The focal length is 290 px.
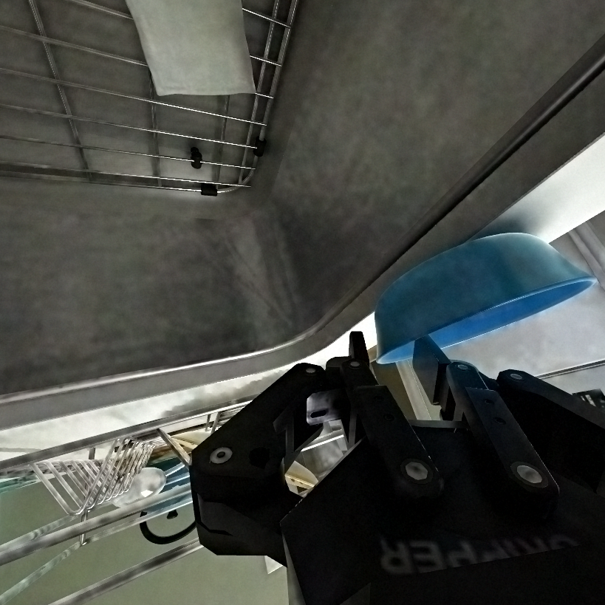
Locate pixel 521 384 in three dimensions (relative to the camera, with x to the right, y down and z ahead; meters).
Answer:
(0.082, 0.031, 0.101)

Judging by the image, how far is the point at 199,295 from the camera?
32.9cm

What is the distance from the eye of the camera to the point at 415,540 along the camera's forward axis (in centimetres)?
5.5

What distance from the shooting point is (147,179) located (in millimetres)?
340

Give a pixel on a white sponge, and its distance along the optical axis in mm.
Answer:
(204, 14), 198 mm

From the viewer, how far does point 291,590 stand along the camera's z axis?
6.1cm

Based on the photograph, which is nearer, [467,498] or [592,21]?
[467,498]

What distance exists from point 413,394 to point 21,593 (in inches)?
56.19

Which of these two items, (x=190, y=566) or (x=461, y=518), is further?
(x=190, y=566)

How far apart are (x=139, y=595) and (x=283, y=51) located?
121.7 centimetres

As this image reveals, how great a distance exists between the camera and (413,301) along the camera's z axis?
0.134 metres

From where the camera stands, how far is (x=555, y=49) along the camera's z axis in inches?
3.85

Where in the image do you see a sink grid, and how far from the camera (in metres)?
[259, 151], 0.320 metres

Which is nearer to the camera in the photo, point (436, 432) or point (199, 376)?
point (436, 432)

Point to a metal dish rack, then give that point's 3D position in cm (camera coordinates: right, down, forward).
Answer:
(16, 549), at (-19.1, 16.7, 21.7)

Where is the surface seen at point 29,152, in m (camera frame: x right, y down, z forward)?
(-0.248, -0.138, 0.297)

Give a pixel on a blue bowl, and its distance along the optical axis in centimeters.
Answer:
(435,287), 12.7 centimeters

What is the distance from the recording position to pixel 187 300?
0.322 meters

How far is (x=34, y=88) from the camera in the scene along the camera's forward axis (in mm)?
255

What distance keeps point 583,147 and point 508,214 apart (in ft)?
0.114

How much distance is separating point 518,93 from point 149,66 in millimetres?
237
